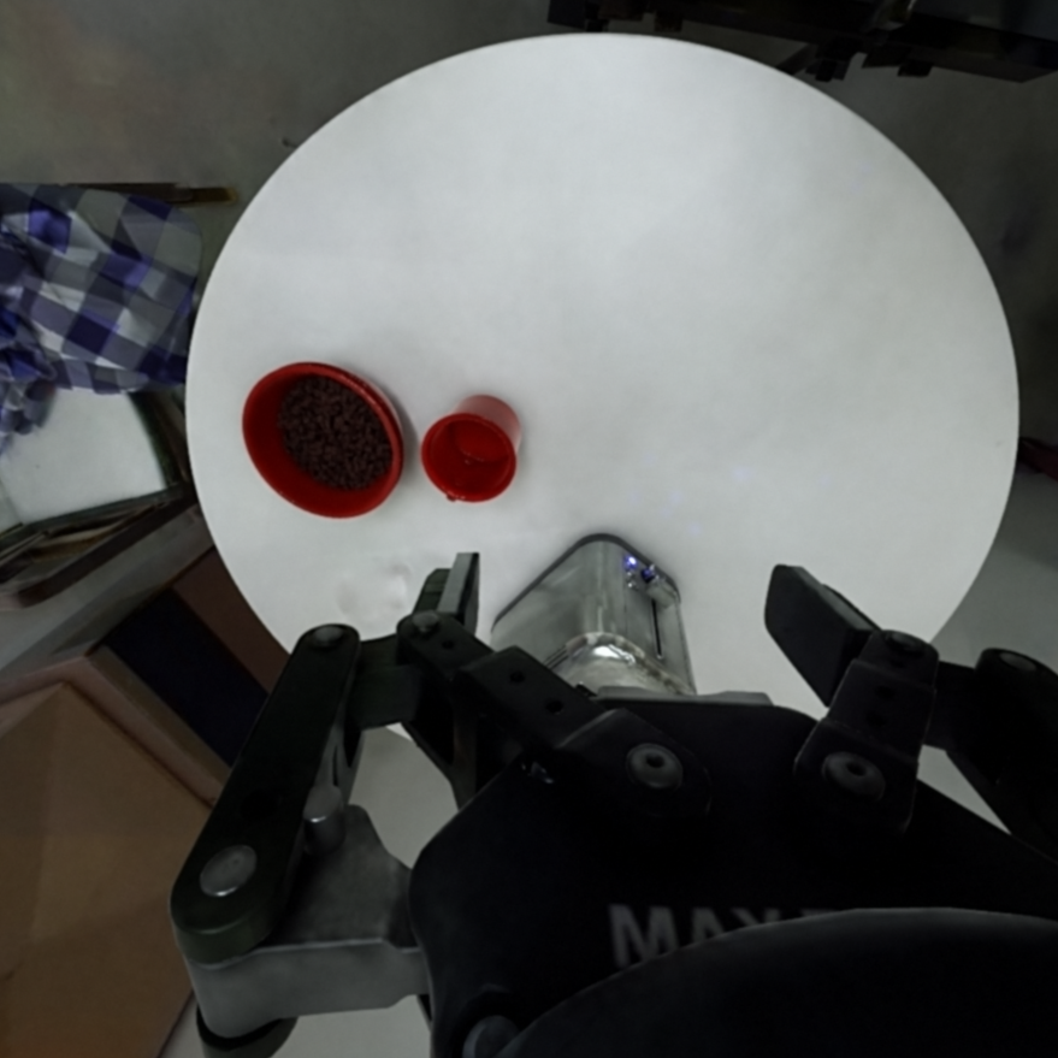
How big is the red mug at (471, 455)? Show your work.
True size ≈ 11.1 cm
Opposite edges: (435, 486), (517, 416)
Size in pixels = √((517 − 435)² + (486 − 416)²) = 108 px
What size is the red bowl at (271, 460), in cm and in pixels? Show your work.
True size ≈ 16.3 cm
Opposite edges: (259, 380), (382, 502)
Size in pixels = √((382 − 259)² + (502 − 380)²) = 173 px
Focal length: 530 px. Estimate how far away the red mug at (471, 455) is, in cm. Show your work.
Distance from the camera = focal length × true size / size in pixels = 530 × 11.1 / 108 = 54.5 cm
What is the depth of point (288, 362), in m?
0.564
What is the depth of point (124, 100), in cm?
112.0
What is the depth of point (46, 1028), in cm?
70.3
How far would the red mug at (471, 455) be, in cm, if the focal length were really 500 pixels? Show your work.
Distance from the camera = focal length × true size / size in pixels = 500 × 11.1 / 108 = 51.4 cm
